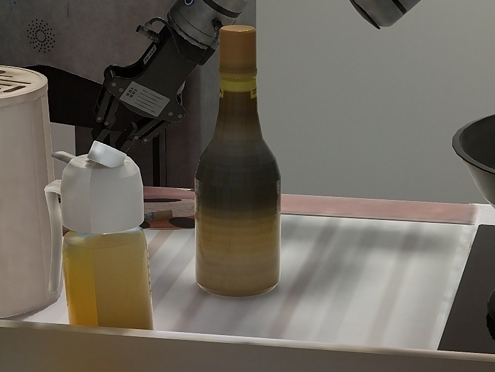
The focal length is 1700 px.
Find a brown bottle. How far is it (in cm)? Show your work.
Location: (240, 162)
Edge pixels: (238, 25), (238, 296)
Span in pixels = 296 − 25 = 271 px
Actual span ≈ 24.8 cm
Distance = focal length × actual span / span in pixels = 1700 × 24.8 / 271 = 155.6 cm
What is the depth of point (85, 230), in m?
1.33
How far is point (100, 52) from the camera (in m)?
1.93
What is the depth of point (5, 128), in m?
1.46
